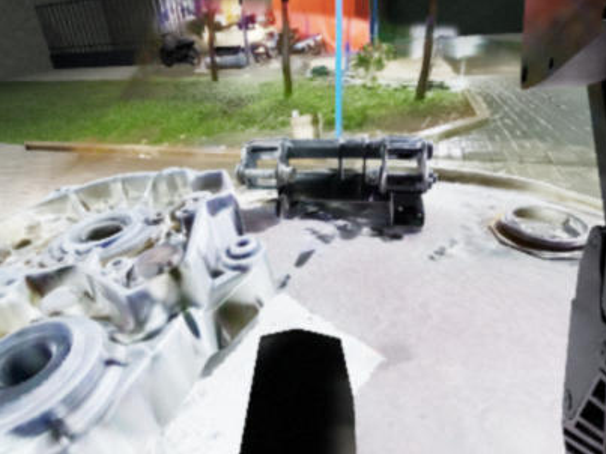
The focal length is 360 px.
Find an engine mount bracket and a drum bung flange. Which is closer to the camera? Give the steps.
Engine mount bracket: pixel (408, 187), depth ≈ 35.1 cm
Drum bung flange: pixel (531, 245), depth ≈ 28.8 cm
Depths: 28.8 < 35.1
Closer: drum bung flange
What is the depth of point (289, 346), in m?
0.106
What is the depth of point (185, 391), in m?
0.176
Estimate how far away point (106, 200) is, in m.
0.292
